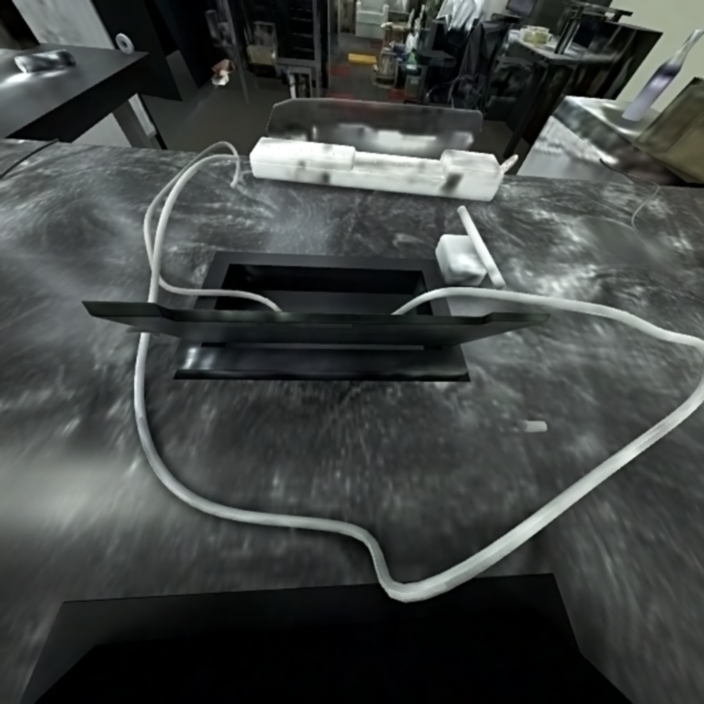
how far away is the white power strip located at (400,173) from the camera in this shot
~288 millimetres

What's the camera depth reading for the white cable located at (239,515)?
~119 millimetres

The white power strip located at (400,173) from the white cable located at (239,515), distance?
~364 millimetres

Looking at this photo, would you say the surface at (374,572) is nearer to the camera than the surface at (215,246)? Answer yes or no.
yes

